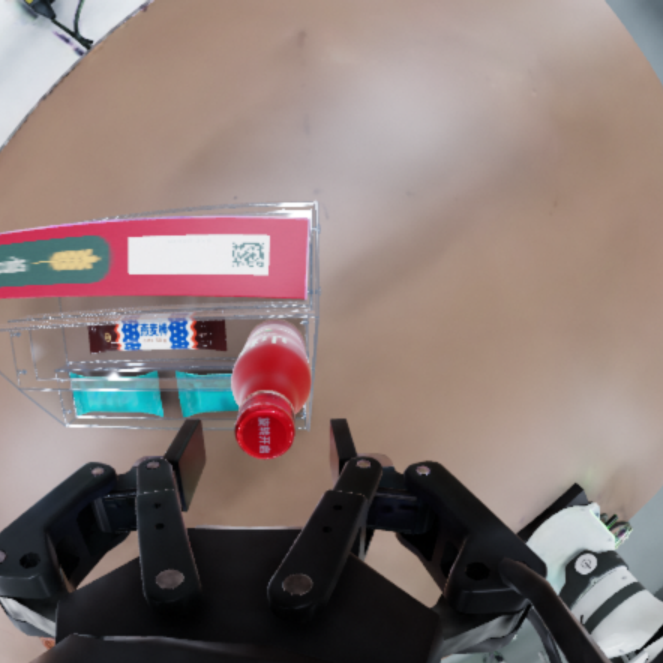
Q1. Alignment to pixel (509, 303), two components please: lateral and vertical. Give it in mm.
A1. Shift 280 mm right and 38 mm up.

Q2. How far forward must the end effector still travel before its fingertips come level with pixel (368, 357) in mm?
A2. Around 265 mm to go.

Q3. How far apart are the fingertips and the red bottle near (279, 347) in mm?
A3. I'd put it at 79 mm.

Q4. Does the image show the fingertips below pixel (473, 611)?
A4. No.

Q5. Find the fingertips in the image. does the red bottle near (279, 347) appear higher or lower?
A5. The red bottle near (279, 347) is higher in the image.

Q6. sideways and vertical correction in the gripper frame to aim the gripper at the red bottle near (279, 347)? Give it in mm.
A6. Go 4 mm right and 24 mm up.

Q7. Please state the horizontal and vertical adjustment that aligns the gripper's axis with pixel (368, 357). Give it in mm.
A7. It's 100 mm right and 31 mm down in the gripper's frame.

